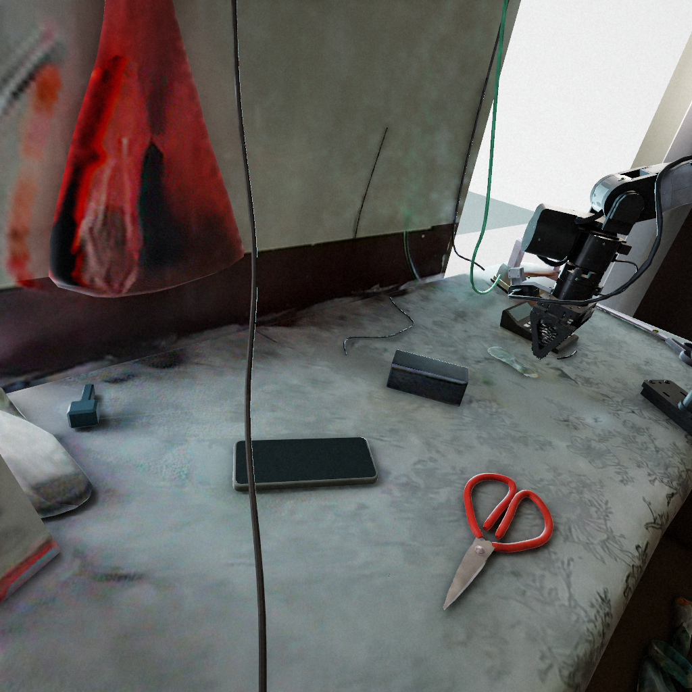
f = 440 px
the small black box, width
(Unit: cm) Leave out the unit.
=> 6.7
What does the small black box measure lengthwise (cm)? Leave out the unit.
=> 12.3
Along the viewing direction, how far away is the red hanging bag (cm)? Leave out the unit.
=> 57.3
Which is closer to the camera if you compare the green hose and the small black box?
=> small black box
